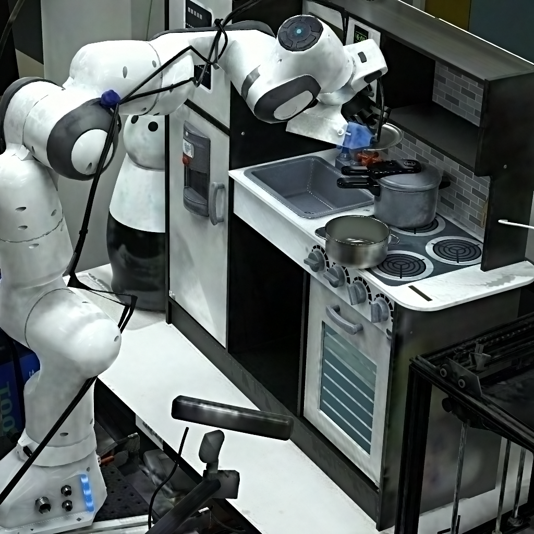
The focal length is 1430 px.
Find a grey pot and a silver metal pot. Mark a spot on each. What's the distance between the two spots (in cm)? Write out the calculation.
Grey pot: pixel (420, 205), depth: about 271.9 cm
Silver metal pot: pixel (359, 241), depth: about 267.6 cm
Gap across the image: about 13.8 cm
Depth gap = 271.9 - 267.6 = 4.3 cm
Distance = sqrt(gap across the image^2 + depth gap^2) = sqrt(13.8^2 + 4.3^2) = 14.5 cm
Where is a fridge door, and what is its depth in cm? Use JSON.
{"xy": [199, 298], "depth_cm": 324.1}
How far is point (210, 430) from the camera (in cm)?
303.8
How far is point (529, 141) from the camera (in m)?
2.508
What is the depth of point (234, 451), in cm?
297.4
